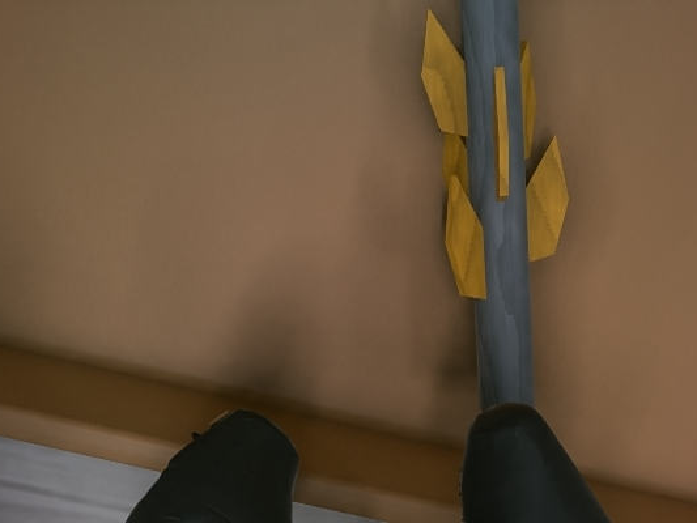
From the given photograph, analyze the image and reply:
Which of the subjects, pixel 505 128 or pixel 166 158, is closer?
pixel 505 128

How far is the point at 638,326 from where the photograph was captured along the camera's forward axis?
18.0cm

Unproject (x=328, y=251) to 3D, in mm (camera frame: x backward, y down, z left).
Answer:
(-178, -2, 4)

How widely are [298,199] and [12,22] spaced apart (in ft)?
0.209

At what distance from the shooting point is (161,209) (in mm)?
177

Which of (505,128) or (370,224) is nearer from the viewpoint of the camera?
(505,128)

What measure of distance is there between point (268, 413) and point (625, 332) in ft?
0.244

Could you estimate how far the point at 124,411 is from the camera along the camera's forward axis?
168 millimetres

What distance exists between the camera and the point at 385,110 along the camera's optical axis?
0.568 ft

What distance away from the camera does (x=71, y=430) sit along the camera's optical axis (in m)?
0.161

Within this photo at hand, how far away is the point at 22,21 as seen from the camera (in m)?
0.171

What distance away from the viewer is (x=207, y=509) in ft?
0.353

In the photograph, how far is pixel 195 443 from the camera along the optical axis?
115 millimetres

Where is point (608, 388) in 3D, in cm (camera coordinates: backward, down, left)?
(-18.3, 2.6, -5.4)

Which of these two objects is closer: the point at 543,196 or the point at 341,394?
the point at 543,196

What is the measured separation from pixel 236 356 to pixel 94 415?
0.031m

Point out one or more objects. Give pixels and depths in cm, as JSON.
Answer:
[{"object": "dead stem", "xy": [504, 221], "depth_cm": 16.1}]
